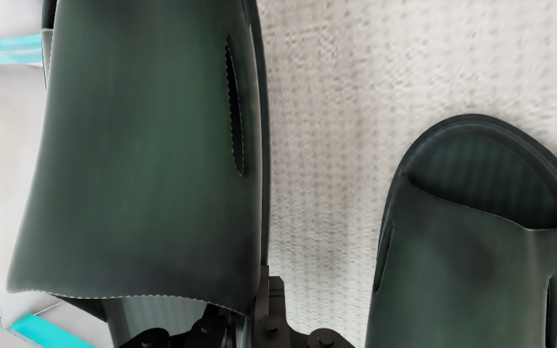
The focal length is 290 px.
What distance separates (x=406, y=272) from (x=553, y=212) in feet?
0.32

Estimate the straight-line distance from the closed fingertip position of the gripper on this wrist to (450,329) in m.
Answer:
0.12

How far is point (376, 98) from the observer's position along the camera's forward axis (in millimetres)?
214

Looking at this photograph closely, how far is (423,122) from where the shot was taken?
20.5 cm

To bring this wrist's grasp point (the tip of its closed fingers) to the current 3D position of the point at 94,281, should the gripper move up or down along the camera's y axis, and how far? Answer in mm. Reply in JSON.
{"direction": "up", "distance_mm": 23}

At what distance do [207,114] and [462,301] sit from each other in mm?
167

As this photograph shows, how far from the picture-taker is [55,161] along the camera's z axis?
0.10 metres

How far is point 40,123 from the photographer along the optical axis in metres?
0.35

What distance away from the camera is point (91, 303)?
0.17 meters

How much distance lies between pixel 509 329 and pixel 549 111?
0.425 ft

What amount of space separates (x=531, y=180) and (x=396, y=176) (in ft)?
0.25

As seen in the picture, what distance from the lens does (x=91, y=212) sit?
92mm

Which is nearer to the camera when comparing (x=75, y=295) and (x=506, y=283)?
(x=75, y=295)

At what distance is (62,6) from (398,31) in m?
0.19

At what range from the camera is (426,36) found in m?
0.19

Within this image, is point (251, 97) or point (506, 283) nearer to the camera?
point (251, 97)

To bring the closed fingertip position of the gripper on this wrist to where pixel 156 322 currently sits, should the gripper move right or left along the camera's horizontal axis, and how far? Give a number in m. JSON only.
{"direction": "left", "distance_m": 0.062}

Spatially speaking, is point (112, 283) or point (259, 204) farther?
point (259, 204)

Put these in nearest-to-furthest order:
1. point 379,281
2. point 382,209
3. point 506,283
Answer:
1. point 506,283
2. point 379,281
3. point 382,209

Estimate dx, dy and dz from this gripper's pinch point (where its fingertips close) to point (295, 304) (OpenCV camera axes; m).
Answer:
(0.030, 0.073, 0.149)

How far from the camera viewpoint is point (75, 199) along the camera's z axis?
94mm

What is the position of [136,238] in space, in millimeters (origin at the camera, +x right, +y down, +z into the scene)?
(-45, 21, 92)

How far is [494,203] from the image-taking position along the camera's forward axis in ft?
0.62

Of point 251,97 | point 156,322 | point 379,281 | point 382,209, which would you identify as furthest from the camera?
point 382,209

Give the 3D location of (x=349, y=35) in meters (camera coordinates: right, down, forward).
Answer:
(0.051, -0.101, 0.211)

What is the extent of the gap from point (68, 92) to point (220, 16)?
0.192 ft

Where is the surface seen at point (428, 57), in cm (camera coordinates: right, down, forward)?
(10.0, -7.8, 19.5)
